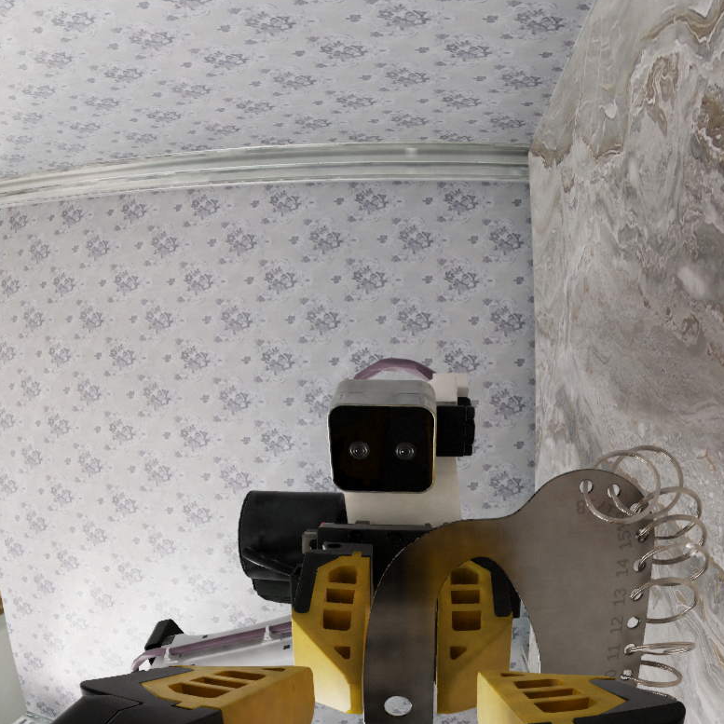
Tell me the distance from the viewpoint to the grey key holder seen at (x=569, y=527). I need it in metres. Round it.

0.14 meters

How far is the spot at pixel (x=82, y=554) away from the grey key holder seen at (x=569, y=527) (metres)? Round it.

0.90 meters

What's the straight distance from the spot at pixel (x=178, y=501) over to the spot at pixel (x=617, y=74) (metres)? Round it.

0.78 meters

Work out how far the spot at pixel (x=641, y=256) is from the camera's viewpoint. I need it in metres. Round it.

0.32 meters

